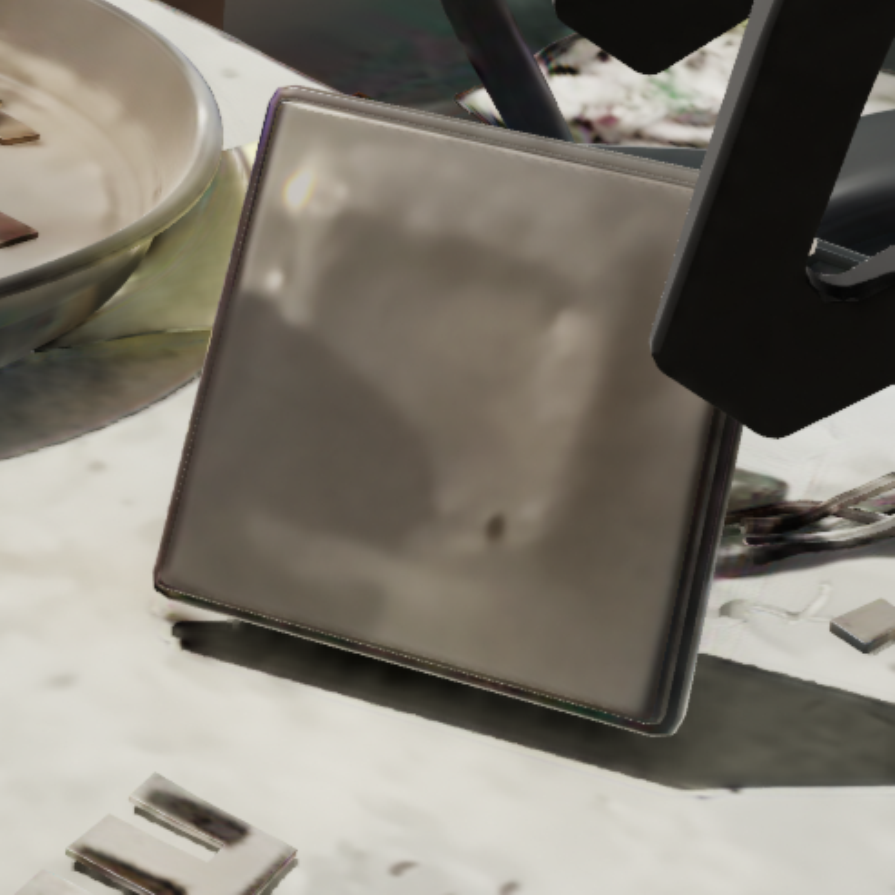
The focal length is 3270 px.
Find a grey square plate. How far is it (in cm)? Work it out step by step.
Location: (398, 491)
Edge pixels: (412, 669), (544, 136)
Size in the image = √((544 − 412)² + (669 − 136)²) = 549 px
Physical size ≈ 8.4 cm
Distance = focal length × physical size / size in the image = 3270 × 8.4 / 549 = 50.0 cm
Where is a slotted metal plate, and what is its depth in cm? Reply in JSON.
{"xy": [131, 846], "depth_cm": 45.8}
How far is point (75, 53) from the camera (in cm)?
72.8
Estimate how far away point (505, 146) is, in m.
0.503
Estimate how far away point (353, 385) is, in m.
0.506
